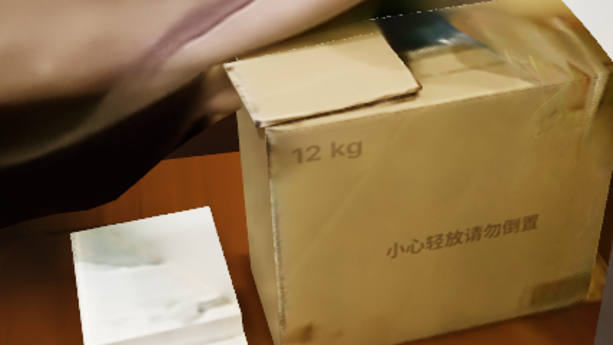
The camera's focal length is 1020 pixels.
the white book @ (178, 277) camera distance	84.4 cm
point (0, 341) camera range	85.8 cm
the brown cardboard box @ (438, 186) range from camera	74.0 cm
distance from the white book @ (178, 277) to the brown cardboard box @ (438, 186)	24.0 cm
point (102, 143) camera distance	77.5 cm
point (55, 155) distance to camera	78.2 cm
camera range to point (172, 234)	88.8 cm
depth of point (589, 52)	73.9 cm
